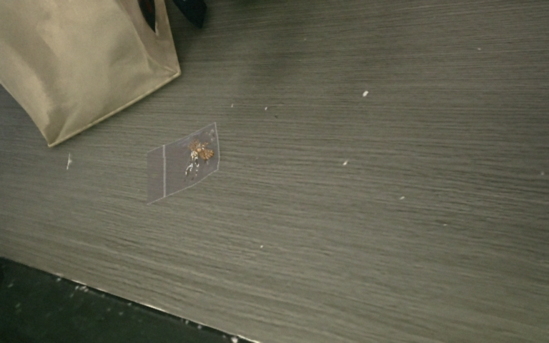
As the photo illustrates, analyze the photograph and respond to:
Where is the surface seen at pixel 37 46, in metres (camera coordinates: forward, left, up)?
(0.425, 0.196, 0.103)

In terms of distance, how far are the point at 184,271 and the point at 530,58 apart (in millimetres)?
267

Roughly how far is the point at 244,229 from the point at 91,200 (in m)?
0.16

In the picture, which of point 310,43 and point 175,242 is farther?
point 310,43

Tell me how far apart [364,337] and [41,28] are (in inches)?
13.59

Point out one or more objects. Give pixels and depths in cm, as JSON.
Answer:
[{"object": "small clear plastic packet", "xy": [177, 176], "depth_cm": 40.1}]

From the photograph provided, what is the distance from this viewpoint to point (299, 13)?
46.9cm

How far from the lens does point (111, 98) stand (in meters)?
0.48

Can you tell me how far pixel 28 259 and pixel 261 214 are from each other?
20.7 centimetres

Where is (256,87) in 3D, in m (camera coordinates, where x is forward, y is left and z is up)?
(0.430, 0.015, 0.070)

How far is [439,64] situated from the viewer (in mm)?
363

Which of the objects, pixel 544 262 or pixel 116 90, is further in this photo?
pixel 116 90

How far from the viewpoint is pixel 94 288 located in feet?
1.21

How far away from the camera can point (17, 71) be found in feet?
1.46

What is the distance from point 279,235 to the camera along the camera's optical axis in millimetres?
331

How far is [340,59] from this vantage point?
0.41 metres

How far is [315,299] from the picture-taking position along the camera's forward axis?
29.4 cm

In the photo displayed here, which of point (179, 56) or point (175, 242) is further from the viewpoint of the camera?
point (179, 56)
